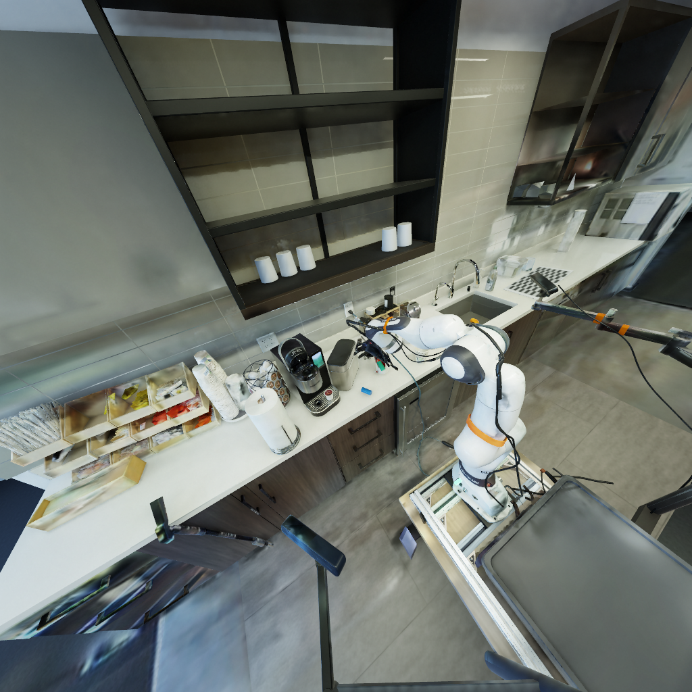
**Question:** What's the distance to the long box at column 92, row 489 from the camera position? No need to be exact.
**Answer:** ~0.99 m.

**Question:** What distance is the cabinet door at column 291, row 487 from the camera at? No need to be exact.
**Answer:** ~1.24 m.

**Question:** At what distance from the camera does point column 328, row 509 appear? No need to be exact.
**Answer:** ~1.57 m.

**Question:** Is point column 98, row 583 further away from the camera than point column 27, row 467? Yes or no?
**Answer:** No.

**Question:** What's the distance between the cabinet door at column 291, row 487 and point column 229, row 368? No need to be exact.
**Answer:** ~0.80 m.

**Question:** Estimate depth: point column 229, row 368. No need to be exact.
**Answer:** ~1.33 m.

